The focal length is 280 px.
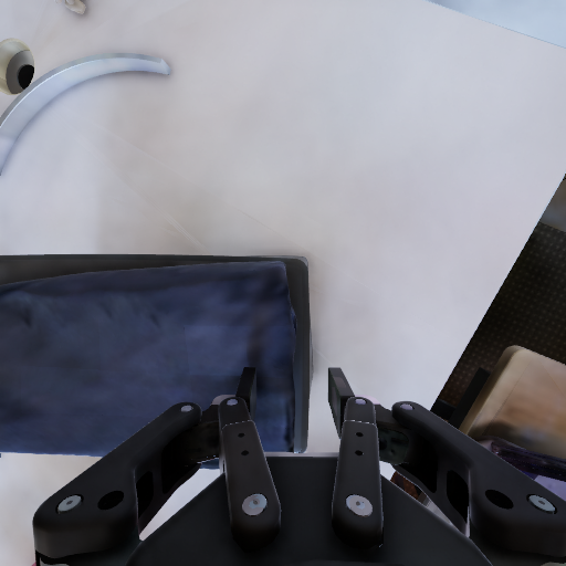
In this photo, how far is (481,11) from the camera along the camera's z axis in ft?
1.506

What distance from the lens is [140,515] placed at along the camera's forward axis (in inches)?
3.49

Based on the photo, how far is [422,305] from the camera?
308 millimetres

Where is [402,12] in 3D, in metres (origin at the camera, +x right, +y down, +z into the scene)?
(0.125, -0.281, 0.286)

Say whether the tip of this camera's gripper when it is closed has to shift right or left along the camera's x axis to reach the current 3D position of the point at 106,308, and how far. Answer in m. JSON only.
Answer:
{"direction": "left", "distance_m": 0.121}

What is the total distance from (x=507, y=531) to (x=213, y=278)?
147 mm

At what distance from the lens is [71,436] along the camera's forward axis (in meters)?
0.194

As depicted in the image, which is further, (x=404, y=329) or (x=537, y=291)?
(x=537, y=291)

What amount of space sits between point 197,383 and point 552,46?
44.4 centimetres

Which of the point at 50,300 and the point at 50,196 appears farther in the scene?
the point at 50,196

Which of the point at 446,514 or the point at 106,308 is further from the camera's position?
the point at 106,308

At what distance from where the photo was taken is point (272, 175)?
12.57 inches

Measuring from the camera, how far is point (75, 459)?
1.290 feet

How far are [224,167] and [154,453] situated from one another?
0.305 m

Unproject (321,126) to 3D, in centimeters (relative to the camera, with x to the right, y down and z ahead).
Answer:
(4.3, -17.4, 30.7)

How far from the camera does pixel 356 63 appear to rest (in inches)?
11.67

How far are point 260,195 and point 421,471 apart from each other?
29.0cm

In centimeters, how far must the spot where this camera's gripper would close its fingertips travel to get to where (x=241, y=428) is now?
7.5

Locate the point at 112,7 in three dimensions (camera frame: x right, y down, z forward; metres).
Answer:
(-0.205, -0.331, 0.330)

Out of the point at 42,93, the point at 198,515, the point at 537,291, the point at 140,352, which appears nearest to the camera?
the point at 198,515

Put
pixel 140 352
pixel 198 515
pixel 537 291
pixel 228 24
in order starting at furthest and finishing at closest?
1. pixel 537 291
2. pixel 228 24
3. pixel 140 352
4. pixel 198 515

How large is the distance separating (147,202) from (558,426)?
73.8 centimetres

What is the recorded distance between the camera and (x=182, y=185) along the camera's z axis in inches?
13.23

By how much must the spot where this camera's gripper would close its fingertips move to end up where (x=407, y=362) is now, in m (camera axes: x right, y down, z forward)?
(0.137, 0.029, 0.146)

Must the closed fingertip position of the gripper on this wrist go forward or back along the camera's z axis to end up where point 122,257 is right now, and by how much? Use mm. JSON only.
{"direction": "forward", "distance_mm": 43}

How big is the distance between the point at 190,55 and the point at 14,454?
1.975 feet

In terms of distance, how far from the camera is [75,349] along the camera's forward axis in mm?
187
